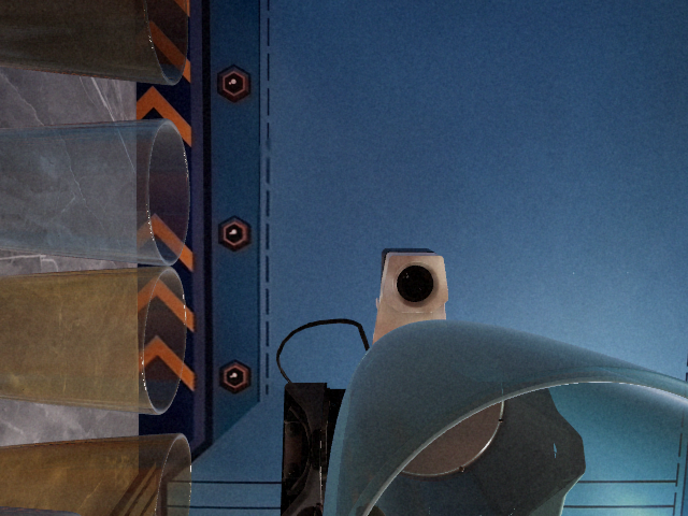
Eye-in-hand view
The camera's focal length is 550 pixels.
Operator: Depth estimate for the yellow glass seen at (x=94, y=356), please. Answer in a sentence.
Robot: The distance from the camera to the yellow glass seen at (x=94, y=356) is 27.7 cm.
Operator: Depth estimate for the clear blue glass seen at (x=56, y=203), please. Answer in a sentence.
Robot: The distance from the camera to the clear blue glass seen at (x=56, y=203) is 28.2 cm.
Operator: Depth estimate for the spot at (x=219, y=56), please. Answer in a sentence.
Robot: The distance from the camera to the spot at (x=219, y=56) is 71.6 cm.
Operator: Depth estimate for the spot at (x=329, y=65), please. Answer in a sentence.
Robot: The distance from the camera to the spot at (x=329, y=65) is 72.1 cm.
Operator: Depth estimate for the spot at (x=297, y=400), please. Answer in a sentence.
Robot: The distance from the camera to the spot at (x=297, y=400) is 26.1 cm.
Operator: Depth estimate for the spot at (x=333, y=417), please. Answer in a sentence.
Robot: The distance from the camera to the spot at (x=333, y=417) is 30.8 cm.
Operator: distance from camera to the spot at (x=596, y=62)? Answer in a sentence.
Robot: As far as I can tell, the spot at (x=596, y=62) is 72.3 cm from the camera.
